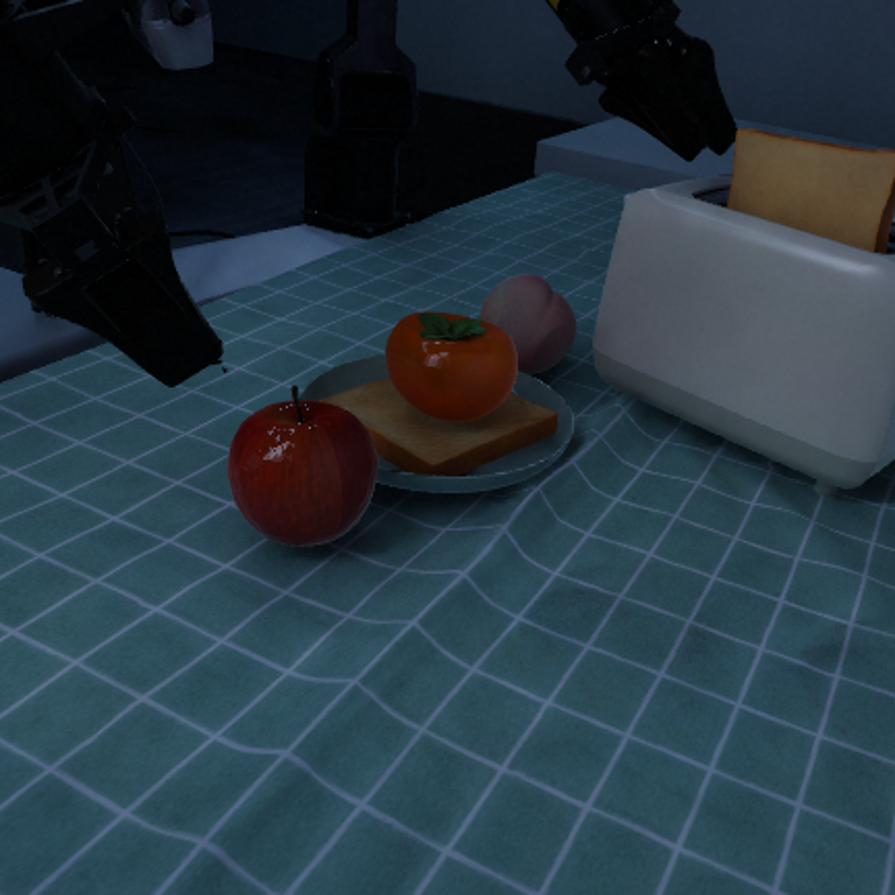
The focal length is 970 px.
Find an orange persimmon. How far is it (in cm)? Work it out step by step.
Position in the image: (427, 342)
Edge pixels: (385, 351), (513, 383)
Apparent size = sqrt((513 - 385)^2 + (383 - 351)^2) = 132 px
Real size: about 8.2 cm
Depth = focal length * real size / apparent size = 970 * 8.2 / 132 = 60.3 cm
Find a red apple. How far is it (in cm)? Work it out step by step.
Position in the image: (307, 502)
Edge pixels: (234, 438), (368, 505)
Apparent size = sqrt((368 - 234)^2 + (505 - 438)^2) = 150 px
Real size: about 7.7 cm
Depth = focal length * real size / apparent size = 970 * 7.7 / 150 = 49.8 cm
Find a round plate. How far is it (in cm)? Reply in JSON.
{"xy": [504, 477], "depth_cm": 58.0}
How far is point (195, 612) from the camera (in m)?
0.470
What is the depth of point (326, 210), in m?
1.049
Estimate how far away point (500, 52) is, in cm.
200.1
